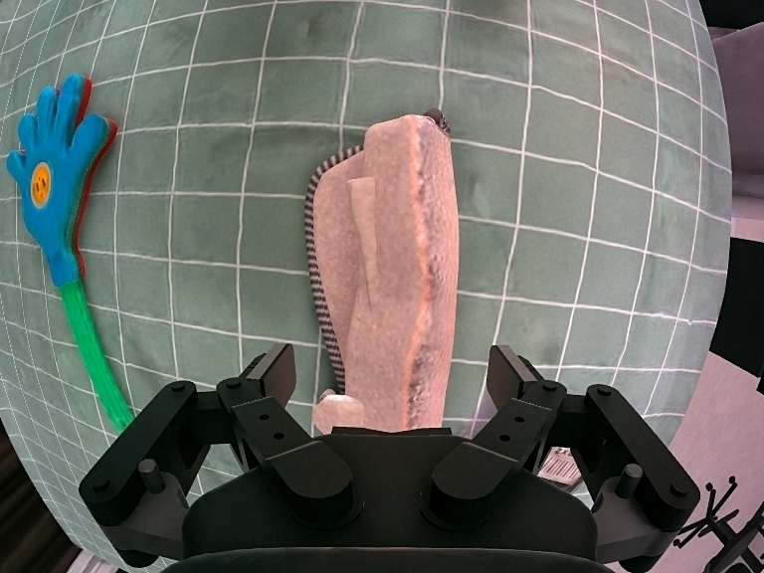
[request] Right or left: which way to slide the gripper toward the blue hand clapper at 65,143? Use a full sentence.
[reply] Relative to my fingers, the blue hand clapper at 65,143 is on my left.
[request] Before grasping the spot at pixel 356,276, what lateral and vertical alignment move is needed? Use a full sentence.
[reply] The planar move that aligns the end effector with the spot at pixel 356,276 is 1.7cm to the left and 3.5cm up.
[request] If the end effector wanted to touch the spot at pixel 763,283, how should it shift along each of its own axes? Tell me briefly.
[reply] You'd move 40.2cm to the right, 2.6cm up and 6.7cm forward.
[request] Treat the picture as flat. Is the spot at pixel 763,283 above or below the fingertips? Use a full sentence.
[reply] The spot at pixel 763,283 appears above the fingertips in the picture.
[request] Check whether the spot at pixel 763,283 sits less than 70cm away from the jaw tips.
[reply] Yes
